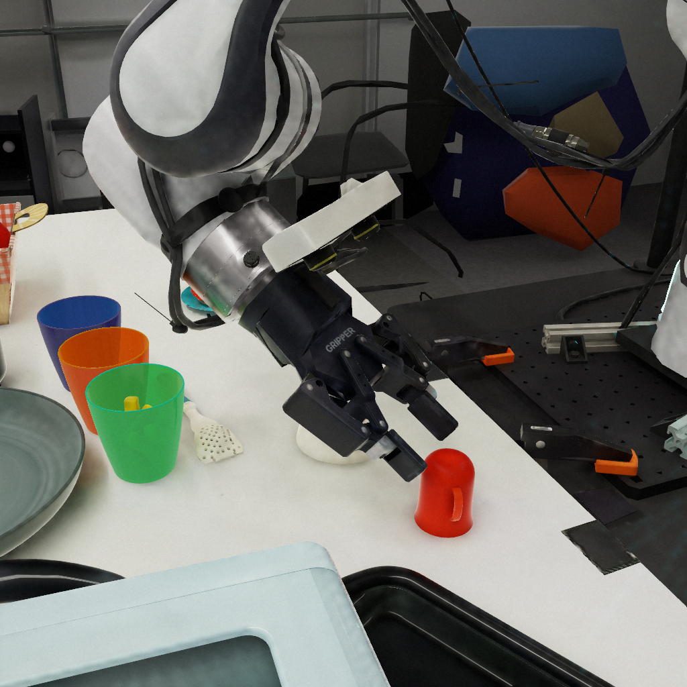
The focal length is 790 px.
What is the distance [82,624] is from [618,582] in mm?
414

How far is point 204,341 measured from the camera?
34.57 inches

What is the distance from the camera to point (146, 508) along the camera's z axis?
0.619 m

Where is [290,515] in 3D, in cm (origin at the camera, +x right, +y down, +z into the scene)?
(-4.1, 13.4, 61.4)

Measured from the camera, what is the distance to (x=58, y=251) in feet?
3.693

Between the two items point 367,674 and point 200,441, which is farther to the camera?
point 200,441

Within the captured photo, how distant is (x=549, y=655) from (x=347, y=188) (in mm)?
336

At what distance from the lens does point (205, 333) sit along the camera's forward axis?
89.8 cm

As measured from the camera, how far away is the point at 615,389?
32.19 inches

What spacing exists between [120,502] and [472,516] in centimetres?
27.7

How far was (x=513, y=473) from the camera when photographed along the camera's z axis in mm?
666

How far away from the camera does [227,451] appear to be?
0.681 m

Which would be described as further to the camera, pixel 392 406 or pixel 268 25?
pixel 392 406

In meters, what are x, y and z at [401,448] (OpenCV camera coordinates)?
(0.041, 0.074, 0.556)

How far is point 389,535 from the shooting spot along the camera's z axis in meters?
0.595

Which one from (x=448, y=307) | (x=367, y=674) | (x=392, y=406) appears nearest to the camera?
(x=367, y=674)

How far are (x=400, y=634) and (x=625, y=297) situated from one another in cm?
68.8
